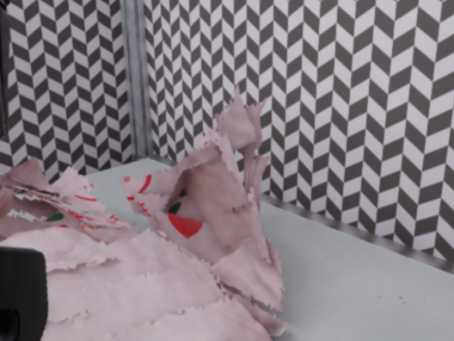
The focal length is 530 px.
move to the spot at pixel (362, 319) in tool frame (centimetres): 12.7 right / 18.9 down / 36.1 forward
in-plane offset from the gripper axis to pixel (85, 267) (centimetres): 10.2 left / 10.6 down
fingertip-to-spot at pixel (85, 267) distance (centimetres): 31.3
